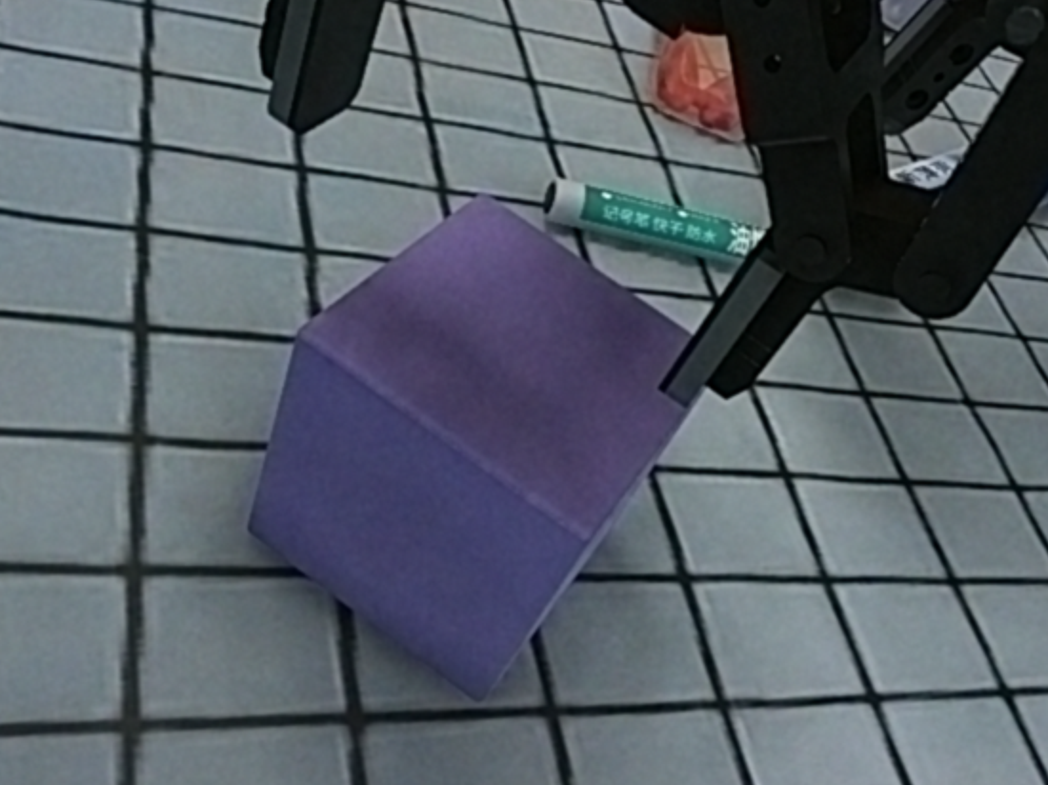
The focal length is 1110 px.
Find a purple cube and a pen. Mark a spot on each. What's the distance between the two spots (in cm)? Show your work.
Purple cube: at (467, 370), depth ≈ 22.2 cm
Pen: at (578, 201), depth ≈ 37.4 cm
Difference across the image ≈ 7.4 cm
Depth difference = 37.4 - 22.2 = 15.2 cm
Straight-line distance = √(difference across the image² + depth difference²) = √(7.4² + 15.2²) = 16.9 cm
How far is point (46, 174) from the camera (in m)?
0.316
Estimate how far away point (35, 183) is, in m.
0.313
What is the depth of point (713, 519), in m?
0.320
